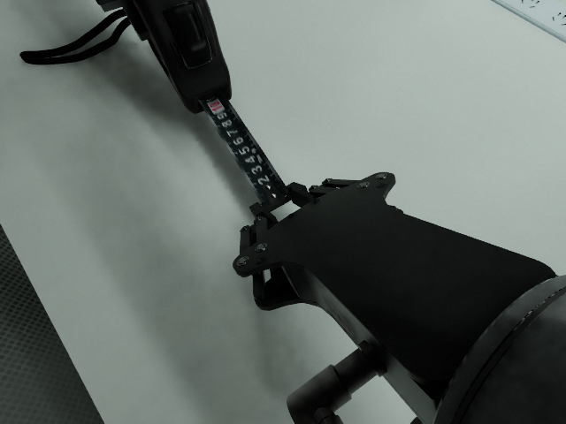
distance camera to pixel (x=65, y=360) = 19.8 centimetres
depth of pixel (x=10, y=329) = 18.7 centimetres
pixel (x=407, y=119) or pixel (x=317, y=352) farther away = Pixel (x=407, y=119)
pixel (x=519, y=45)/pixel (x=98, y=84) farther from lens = Pixel (x=519, y=45)
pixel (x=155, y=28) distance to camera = 16.5 centimetres
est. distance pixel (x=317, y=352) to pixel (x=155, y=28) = 23.9 centimetres
